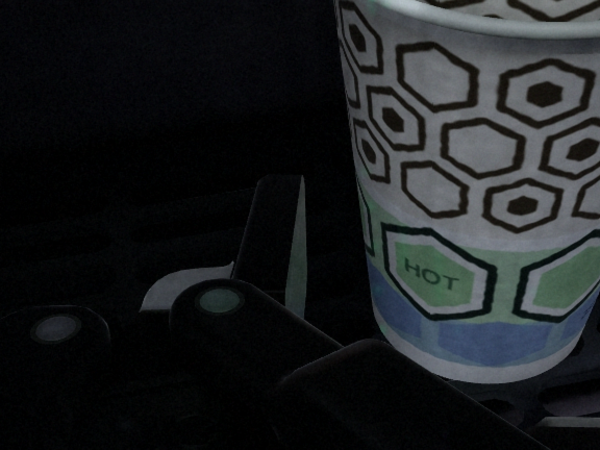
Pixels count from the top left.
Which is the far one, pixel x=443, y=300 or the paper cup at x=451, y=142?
pixel x=443, y=300
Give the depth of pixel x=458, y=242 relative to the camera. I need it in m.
0.211 m
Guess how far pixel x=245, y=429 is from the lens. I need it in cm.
11.4 cm
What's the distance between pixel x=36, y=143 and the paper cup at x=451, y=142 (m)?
0.180 m
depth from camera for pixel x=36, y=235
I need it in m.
0.298 m
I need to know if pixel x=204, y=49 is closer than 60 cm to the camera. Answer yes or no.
yes
